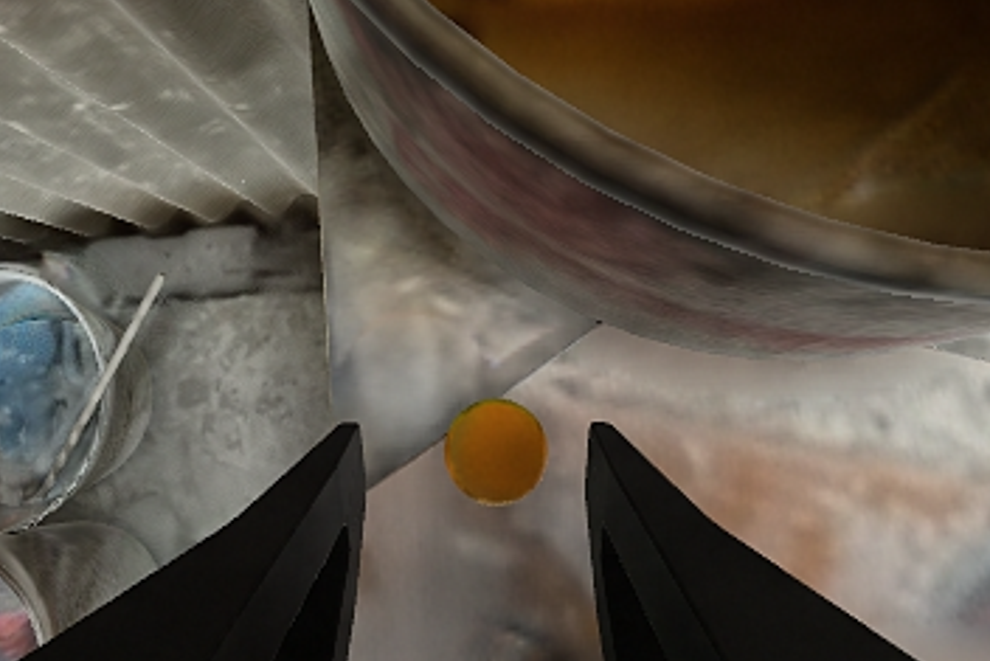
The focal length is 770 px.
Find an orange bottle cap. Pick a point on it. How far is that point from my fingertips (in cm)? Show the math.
Where the fingertips would meet: at (475, 456), depth ~ 11.6 cm
Orange bottle cap: at (487, 468), depth ~ 13.0 cm
Ahead = object depth - fingertip depth = 13.0 - 11.6 = 1.4 cm
Right of the fingertips ~ 0.2 cm
Down from the fingertips ~ 0.6 cm
Distance = sqrt(ahead**2 + right**2 + down**2) = sqrt(1.4**2 + 0.2**2 + 0.6**2) = 1.5 cm
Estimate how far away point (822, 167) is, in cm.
13.3
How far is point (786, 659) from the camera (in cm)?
5.6
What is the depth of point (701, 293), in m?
0.10
